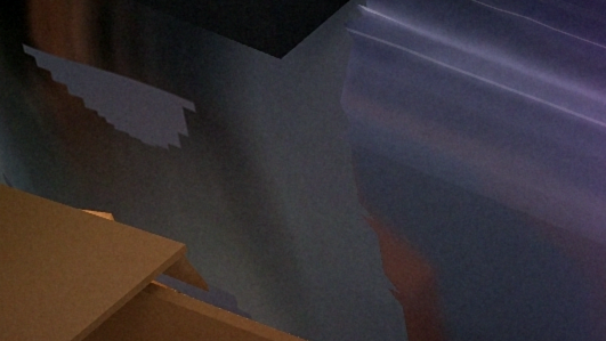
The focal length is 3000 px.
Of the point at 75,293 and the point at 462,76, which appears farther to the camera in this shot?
the point at 462,76

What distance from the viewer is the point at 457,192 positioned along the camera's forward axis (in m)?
1.276

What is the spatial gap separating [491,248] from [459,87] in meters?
0.072

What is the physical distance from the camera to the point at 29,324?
1168mm

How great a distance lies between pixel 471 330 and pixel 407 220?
0.059 m

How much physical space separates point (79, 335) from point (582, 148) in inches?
8.86

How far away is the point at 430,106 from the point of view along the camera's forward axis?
1274 mm

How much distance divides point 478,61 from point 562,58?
0.038 m

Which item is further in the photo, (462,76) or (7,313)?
(462,76)

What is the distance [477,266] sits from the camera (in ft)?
4.254

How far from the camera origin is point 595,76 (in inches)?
48.57

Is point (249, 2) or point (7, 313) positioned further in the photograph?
point (249, 2)

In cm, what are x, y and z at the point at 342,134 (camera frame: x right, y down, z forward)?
(1.7, -1.6, 130.7)

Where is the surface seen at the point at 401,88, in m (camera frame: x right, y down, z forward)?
(0.042, -0.035, 1.283)

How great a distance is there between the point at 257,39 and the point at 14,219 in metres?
0.135

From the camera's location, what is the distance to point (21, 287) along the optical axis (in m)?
1.185

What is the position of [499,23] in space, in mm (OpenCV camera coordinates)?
(83, -62, 1267)

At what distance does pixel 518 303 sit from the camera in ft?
4.243

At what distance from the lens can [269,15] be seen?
1256mm

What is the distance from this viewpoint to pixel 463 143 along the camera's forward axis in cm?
126.6
